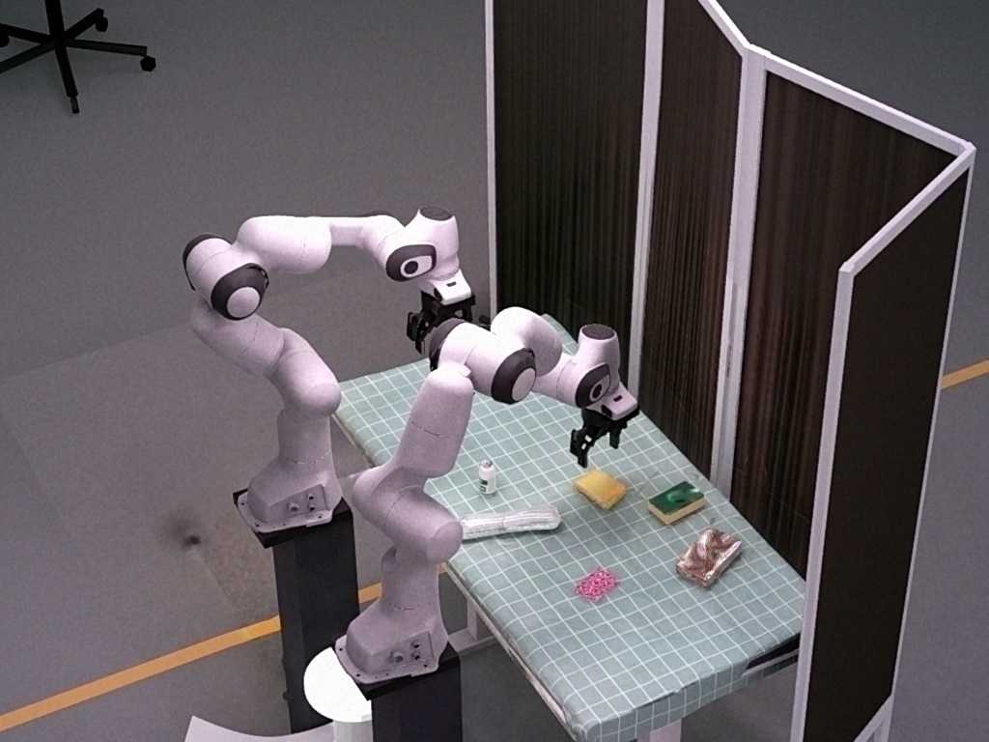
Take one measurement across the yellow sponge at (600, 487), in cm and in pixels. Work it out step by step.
Physical size ≈ 9.7 cm
Opposite edges: (583, 476), (619, 500)
Size in pixels = √((619 − 583)² + (500 − 476)²) = 43 px
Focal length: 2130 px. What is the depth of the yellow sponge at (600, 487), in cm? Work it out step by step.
Depth = focal length × physical size ÷ size in pixels = 2130 × 9.7 ÷ 43 = 480.5 cm
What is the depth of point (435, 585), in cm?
410.9
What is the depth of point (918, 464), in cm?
426.1
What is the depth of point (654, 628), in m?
4.281
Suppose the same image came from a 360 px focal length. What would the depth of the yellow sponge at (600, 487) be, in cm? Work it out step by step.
Depth = focal length × physical size ÷ size in pixels = 360 × 9.7 ÷ 43 = 81.2 cm
